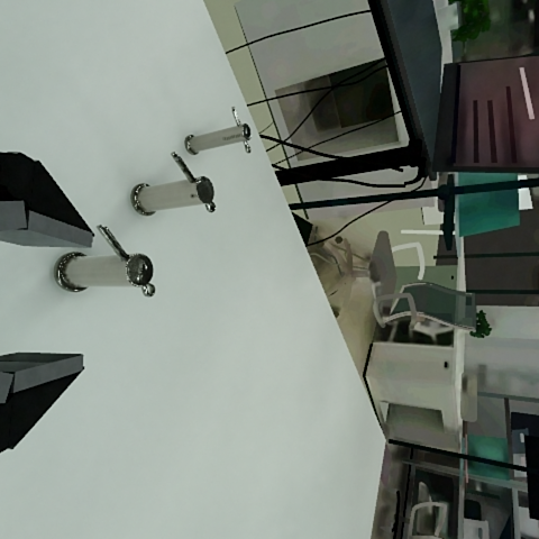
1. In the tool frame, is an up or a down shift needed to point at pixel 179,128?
Up.
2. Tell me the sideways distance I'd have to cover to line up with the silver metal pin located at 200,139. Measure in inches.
Right: 0.5 in.
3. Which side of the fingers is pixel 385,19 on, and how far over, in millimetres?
Right: 189 mm.
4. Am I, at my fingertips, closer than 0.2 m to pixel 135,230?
Yes.
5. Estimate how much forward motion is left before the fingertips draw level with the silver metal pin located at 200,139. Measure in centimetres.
17.2 cm.
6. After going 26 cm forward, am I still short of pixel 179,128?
No.
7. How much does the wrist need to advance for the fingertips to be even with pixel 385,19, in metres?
0.199 m.
